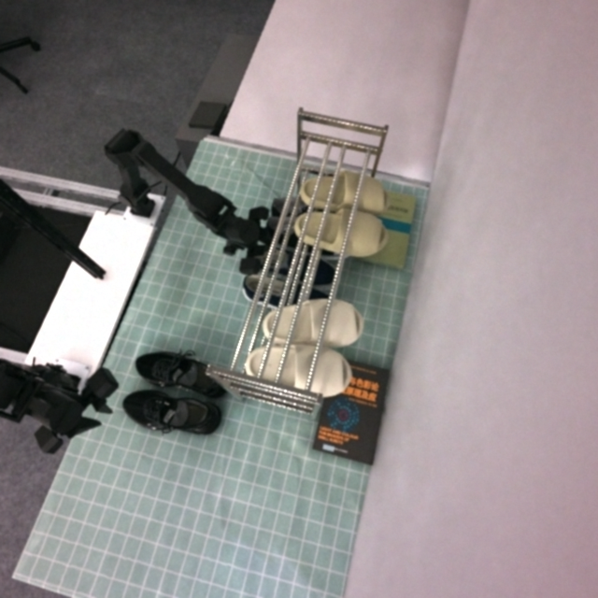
Q: Report the point-to-point distance between the black sneaker @ (185,370) and the black book @ (334,434). Give it in mm.
A: approx. 431 millimetres
Q: Please verify whether the lens is less than 2000 millimetres from the black sneaker @ (185,370).
A: yes
Q: I'm trying to figure out if the point at (62,277) or the black book @ (334,434) is closer to the camera. Which?
A: the black book @ (334,434)
Q: which is deeper the point at (384,97) or the metal shoe rack @ (239,386)
A: the point at (384,97)
Q: How much farther away does the point at (100,177) sit than the point at (17,198), in mm?
A: approx. 1390 millimetres
Q: Depth estimate for the point at (349,17), please. Give it in mm.
A: approx. 1621 millimetres
Q: Where along the depth axis is the point at (212,398), counting from the camera, in mm?
A: approx. 1087 millimetres
Q: depth from camera for the point at (396,258)
Give it in mm.
A: approx. 1220 millimetres
